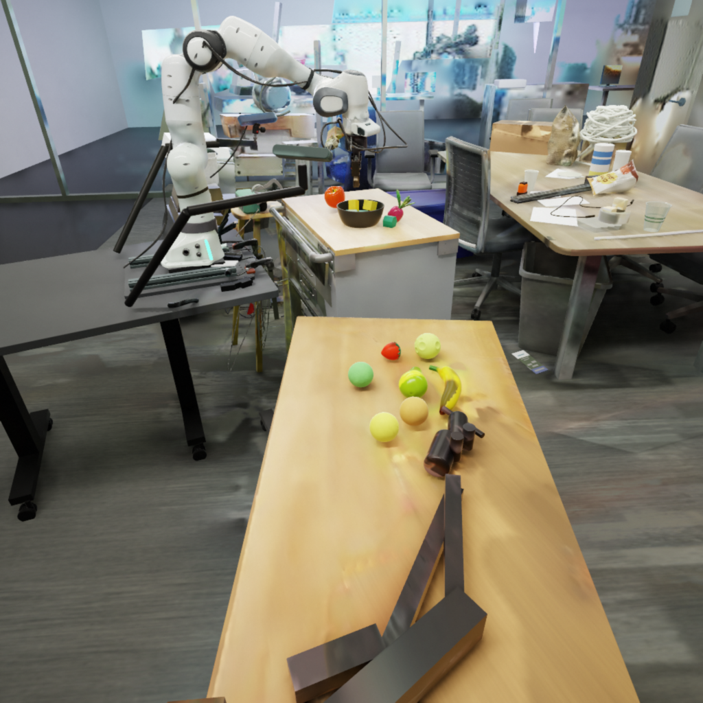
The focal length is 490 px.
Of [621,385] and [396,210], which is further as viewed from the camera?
[621,385]

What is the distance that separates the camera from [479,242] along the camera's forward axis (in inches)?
108.82

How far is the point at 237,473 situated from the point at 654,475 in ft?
5.290

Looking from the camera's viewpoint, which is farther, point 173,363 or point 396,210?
point 173,363

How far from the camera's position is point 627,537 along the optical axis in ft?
5.420

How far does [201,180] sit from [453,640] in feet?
4.880

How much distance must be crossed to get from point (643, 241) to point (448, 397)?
1.531m

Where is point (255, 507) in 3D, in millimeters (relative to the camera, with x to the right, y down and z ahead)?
(-168, 272, 858)

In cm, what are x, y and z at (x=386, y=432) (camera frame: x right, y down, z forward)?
(6.9, 15.7, 96.0)

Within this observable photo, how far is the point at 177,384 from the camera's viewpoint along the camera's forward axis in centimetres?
207.9

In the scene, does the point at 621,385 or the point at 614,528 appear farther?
the point at 621,385

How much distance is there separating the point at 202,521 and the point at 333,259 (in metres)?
1.025

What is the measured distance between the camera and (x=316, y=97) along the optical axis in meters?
1.537

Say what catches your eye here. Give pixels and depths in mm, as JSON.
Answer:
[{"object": "chips bag", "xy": [630, 177], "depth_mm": 2729}, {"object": "light green dimpled ball", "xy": [425, 350], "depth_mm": 1221}, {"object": "striped cylindrical container", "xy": [601, 152], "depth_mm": 2944}]

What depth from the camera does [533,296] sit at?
2.504 m

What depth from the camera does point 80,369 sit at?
2.606 m

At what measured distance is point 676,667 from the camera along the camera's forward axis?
1.304 meters

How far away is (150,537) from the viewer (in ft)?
5.528
